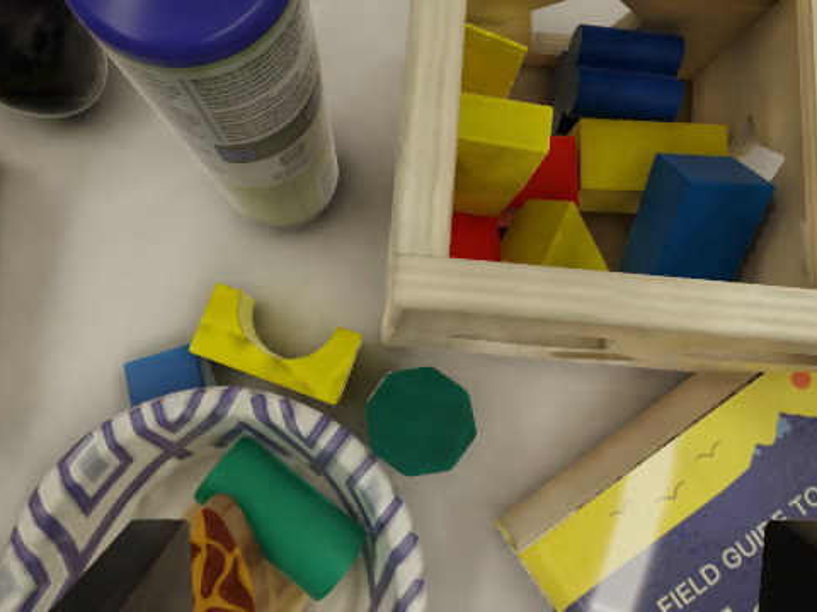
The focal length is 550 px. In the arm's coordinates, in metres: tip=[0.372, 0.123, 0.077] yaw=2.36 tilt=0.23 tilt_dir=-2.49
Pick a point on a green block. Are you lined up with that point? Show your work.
Green block: at (407, 422)
Where the gripper would land: (413, 449)
Error right in the image ~ -0.002 m
Error up in the image ~ 0.009 m
Image right, in the arm's axes = (cos(yaw), sin(yaw)) = (cos(2.36), sin(2.36)) = (-0.710, 0.704)
Image up, in the arm's axes = (-sin(yaw), cos(yaw)) = (-0.704, -0.710)
Move = error right * image right + error up * image up = -0.002 * (-0.710, 0.704) + 0.009 * (-0.704, -0.710) = (-0.005, -0.008) m
Target = tip + move = (0.372, 0.123) + (-0.005, -0.008) = (0.367, 0.115) m
Length of the move = sqrt((-0.005)**2 + (-0.008)**2) = 0.009 m
Lined up (within 0.02 m)? 0.009 < 0.02, so yes
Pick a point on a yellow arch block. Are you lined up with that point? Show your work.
Yellow arch block: at (324, 369)
Where the gripper would land: (413, 449)
Error right in the image ~ -0.034 m
Error up in the image ~ 0.028 m
Image right, in the arm's axes = (cos(yaw), sin(yaw)) = (cos(2.36), sin(2.36)) = (-0.710, 0.704)
Image up, in the arm's axes = (-sin(yaw), cos(yaw)) = (-0.704, -0.710)
Move = error right * image right + error up * image up = -0.034 * (-0.710, 0.704) + 0.028 * (-0.704, -0.710) = (0.004, -0.044) m
Target = tip + move = (0.372, 0.123) + (0.004, -0.044) = (0.376, 0.079) m
Length of the move = sqrt(0.004**2 + (-0.044)**2) = 0.044 m
Lined up (within 0.02 m)? 0.044 >= 0.02, so no
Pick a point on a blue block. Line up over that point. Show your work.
Blue block: at (611, 85)
Where the gripper would land: (413, 449)
Error right in the image ~ 0.075 m
Error up in the image ~ 0.135 m
Image right, in the arm's axes = (cos(yaw), sin(yaw)) = (cos(2.36), sin(2.36)) = (-0.710, 0.704)
Image up, in the arm's axes = (-sin(yaw), cos(yaw)) = (-0.704, -0.710)
Move = error right * image right + error up * image up = 0.075 * (-0.710, 0.704) + 0.135 * (-0.704, -0.710) = (-0.148, -0.043) m
Target = tip + move = (0.372, 0.123) + (-0.148, -0.043) = (0.224, 0.080) m
Length of the move = sqrt((-0.148)**2 + (-0.043)**2) = 0.154 m
Lined up before moving (within 0.02 m)? 0.154 >= 0.02, so no
